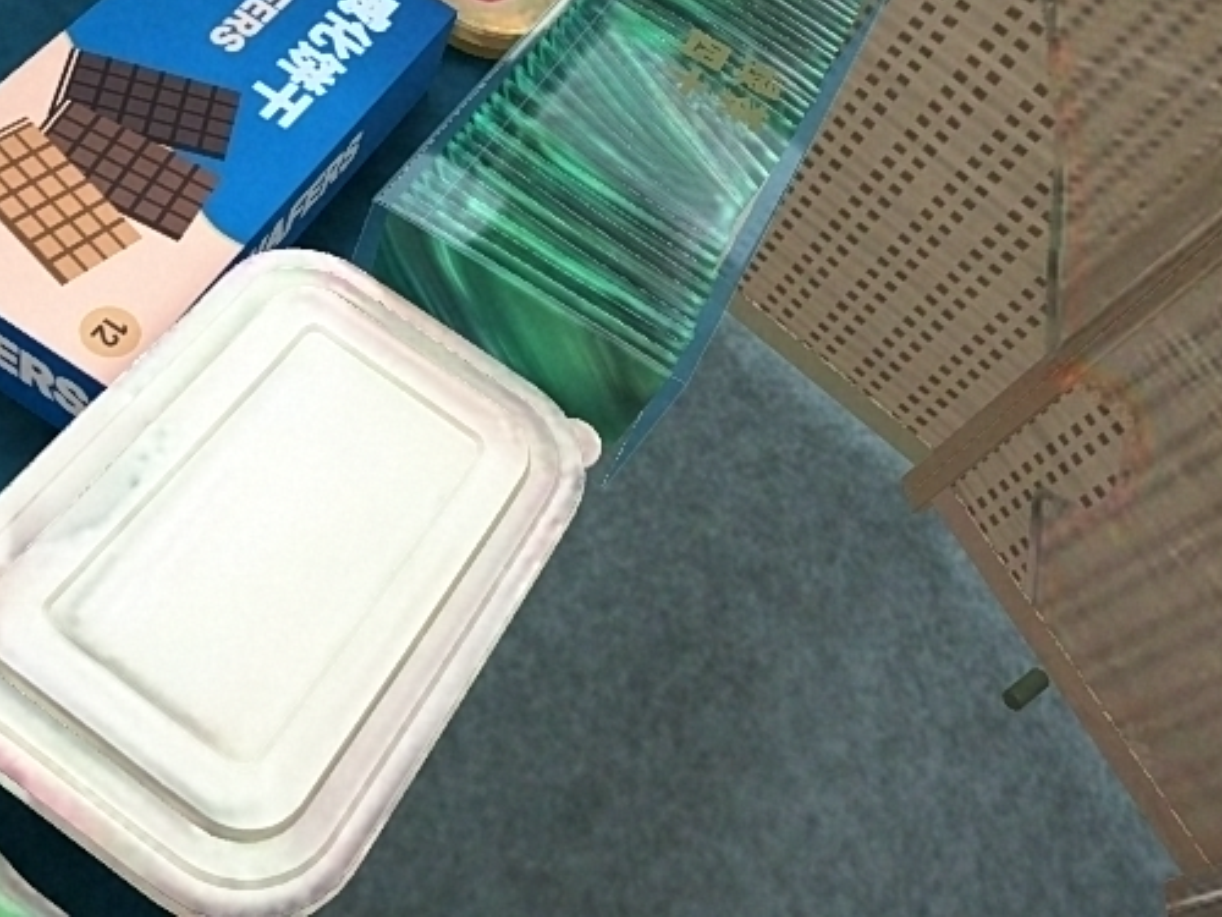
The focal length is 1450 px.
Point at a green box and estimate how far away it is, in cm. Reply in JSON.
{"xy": [595, 275], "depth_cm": 45.9}
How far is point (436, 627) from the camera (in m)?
0.402
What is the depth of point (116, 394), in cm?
41.5
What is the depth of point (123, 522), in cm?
38.9
